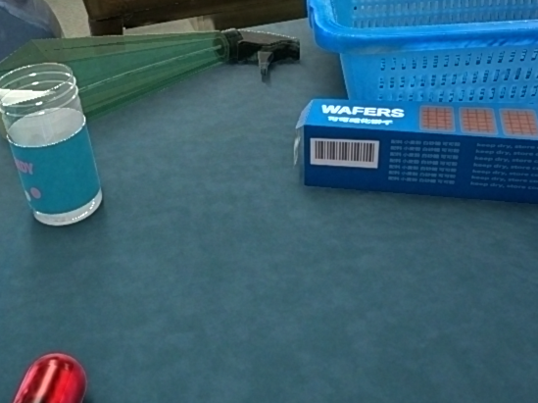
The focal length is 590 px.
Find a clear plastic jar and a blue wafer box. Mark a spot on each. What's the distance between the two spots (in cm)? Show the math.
Clear plastic jar: at (42, 96), depth ≈ 38.1 cm
Blue wafer box: at (467, 151), depth ≈ 39.2 cm
Offset in the image plane ≈ 28.0 cm
Depth offset = 39.2 − 38.1 = 1.1 cm
Total distance = √(offset in the image plane² + depth offset²) = √(28.0² + 1.1²) = 28.0 cm
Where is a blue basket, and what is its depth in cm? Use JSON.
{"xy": [431, 54], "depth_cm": 43.5}
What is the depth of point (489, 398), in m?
0.28
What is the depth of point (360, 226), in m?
0.40
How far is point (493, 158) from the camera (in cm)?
38.9
